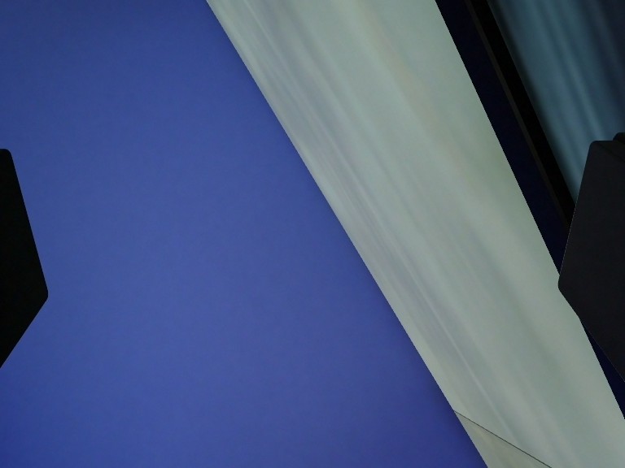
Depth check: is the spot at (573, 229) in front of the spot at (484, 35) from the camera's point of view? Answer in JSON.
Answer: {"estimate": true}
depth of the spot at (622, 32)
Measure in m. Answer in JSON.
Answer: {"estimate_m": 0.137}
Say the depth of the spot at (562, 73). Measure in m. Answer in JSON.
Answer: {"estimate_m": 0.164}
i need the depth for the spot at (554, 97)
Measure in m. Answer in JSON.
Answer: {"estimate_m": 0.172}
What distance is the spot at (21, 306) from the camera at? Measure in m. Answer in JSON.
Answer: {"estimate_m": 0.073}
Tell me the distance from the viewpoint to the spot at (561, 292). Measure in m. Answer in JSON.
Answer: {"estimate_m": 0.081}
